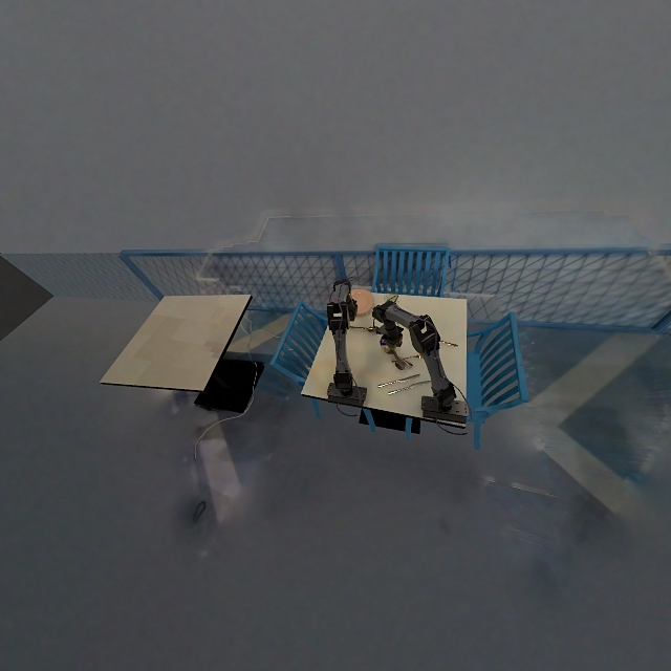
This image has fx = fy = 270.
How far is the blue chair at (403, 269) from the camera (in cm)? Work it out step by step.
Physical span ≈ 50.6 cm
Opposite edges: (375, 267), (446, 272)
Span in the image = sqrt((446 - 375)^2 + (272 - 267)^2) = 71 px
Depth = focal length * physical span / span in the image = 270 * 50.6 / 71 = 192.4 cm
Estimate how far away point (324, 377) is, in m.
1.476
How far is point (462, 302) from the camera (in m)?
1.626
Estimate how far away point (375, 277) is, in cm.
207.3
